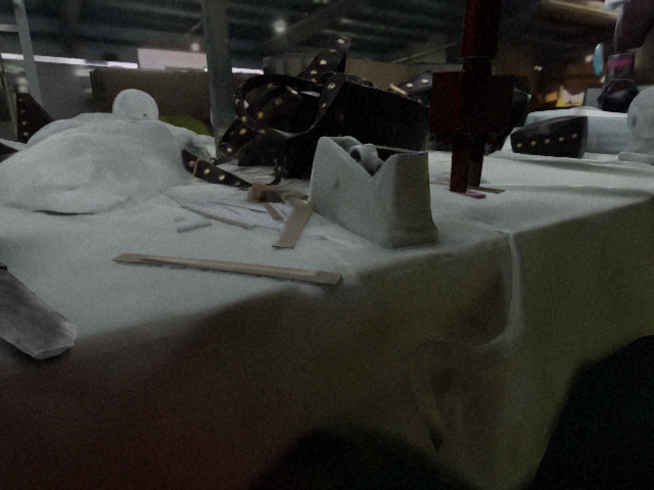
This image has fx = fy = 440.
| camera range to the studded bag at 230,143 | 800 mm. |
| camera range to the short grey strap at 9,302 | 302 mm. |
| camera range to the tan strip at 143,258 | 428 mm. |
| camera range to the tape dispenser at 400,200 | 461 mm. |
| camera range to the spot at 640,129 | 1164 mm. |
| camera range to the spot at 245,210 | 623 mm. |
| the spot at 333,173 depth value | 570 mm. |
| estimated depth of the spot at 243,191 | 766 mm. |
